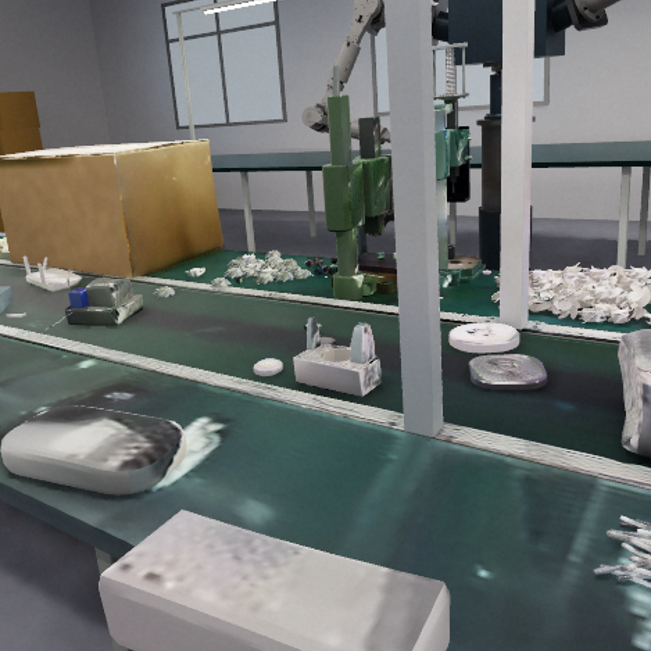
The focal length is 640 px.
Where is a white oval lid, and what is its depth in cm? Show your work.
Pixel: (499, 335)
Endpoints: (448, 337), (519, 337)
Apparent span = 519 - 448 = 71 px
Actual span ≈ 11.8 cm
Distance from the camera = focal length · actual span / apparent span = 640 · 11.8 / 71 = 106.4 cm
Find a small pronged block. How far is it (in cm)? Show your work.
Pixel: (353, 376)
Endpoints: (307, 347), (380, 364)
Apparent span = √((380 - 307)² + (364 - 347)²) = 75 px
Actual span ≈ 12.5 cm
Distance from the camera = focal length · actual span / apparent span = 640 · 12.5 / 75 = 106.7 cm
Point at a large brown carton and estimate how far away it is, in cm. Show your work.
Pixel: (74, 218)
Endpoints: (2, 220), (216, 202)
Apparent span = √((216 - 2)² + (220 - 202)²) = 215 px
Actual span ≈ 68.8 cm
Distance from the camera = focal length · actual span / apparent span = 640 · 68.8 / 215 = 204.8 cm
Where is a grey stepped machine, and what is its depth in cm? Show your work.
Pixel: (110, 307)
Endpoints: (69, 301), (142, 301)
Apparent span = 142 - 69 = 73 px
Actual span ≈ 16.0 cm
Distance from the camera = focal length · actual span / apparent span = 640 · 16.0 / 73 = 140.3 cm
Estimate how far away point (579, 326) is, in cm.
116.6
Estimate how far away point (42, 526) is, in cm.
195.1
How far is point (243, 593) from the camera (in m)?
0.493
